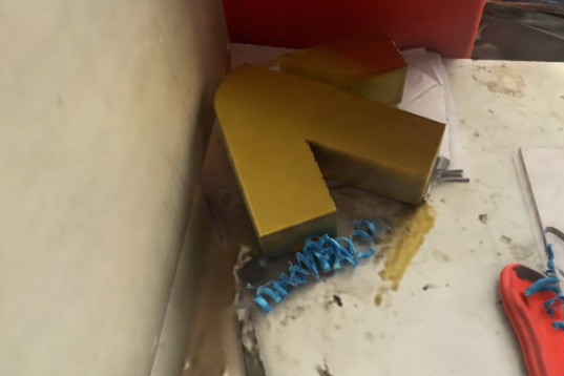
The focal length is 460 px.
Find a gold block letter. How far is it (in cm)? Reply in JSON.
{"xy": [400, 152], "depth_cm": 47.5}
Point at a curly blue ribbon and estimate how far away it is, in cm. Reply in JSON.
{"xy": [336, 250], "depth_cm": 44.5}
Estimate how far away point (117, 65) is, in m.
0.322
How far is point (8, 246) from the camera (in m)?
0.220
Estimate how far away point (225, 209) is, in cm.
49.9
